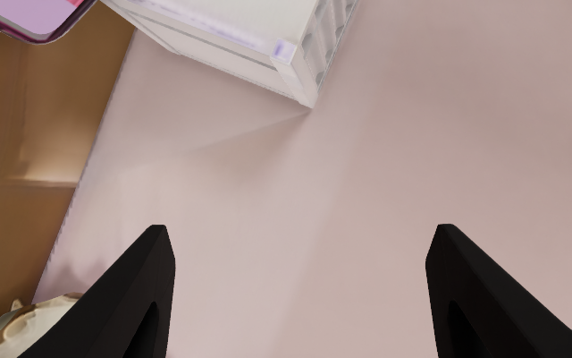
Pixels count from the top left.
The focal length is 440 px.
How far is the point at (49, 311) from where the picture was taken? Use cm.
25.8

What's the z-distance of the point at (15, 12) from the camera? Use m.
0.160

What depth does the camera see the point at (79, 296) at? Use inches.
10.8

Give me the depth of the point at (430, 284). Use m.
0.096

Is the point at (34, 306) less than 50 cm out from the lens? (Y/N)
Y.

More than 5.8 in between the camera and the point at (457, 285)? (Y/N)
N.

